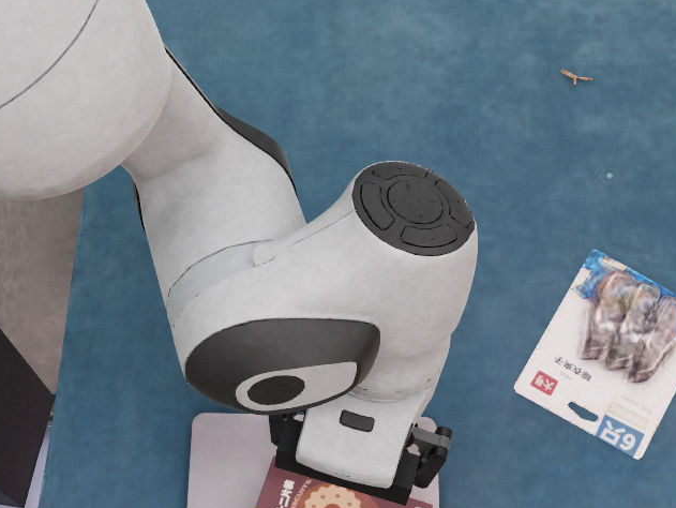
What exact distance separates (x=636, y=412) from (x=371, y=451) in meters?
0.370

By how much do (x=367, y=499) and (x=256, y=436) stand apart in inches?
4.91

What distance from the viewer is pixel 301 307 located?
528 mm

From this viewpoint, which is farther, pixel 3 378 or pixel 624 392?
pixel 3 378

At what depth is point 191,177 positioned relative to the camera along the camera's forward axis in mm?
575

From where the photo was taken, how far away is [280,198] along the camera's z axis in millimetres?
582

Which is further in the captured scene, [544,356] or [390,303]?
[544,356]

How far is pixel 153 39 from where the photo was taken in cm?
38.5

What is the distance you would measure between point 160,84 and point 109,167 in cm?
3.8

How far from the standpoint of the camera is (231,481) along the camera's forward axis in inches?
32.67

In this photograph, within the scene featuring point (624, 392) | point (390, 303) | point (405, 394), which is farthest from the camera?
point (624, 392)

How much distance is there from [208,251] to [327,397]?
10.8cm

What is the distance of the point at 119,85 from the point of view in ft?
1.181

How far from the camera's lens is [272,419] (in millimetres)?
740

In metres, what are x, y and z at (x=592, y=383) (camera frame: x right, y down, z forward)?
(0.230, 0.116, 0.895)

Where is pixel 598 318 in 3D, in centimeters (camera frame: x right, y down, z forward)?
(23.7, 5.9, 90.8)

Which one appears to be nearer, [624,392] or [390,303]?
[390,303]

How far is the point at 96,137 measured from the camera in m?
0.365

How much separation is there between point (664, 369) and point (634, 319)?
52 mm

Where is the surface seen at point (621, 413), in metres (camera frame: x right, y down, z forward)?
(0.253, 0.142, 0.884)

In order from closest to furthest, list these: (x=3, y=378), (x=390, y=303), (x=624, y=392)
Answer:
(x=390, y=303) < (x=624, y=392) < (x=3, y=378)

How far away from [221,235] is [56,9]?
0.774 ft

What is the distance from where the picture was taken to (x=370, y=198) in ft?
1.744
